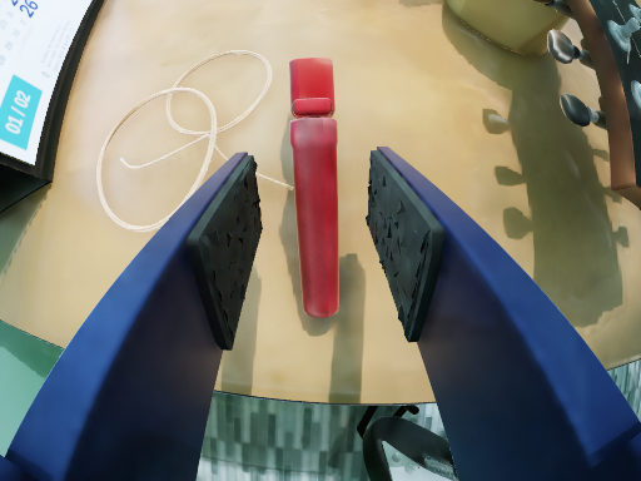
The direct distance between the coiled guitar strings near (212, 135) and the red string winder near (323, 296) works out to 9 cm.
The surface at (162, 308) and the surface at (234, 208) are 3 cm apart.
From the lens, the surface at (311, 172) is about 9 cm away.
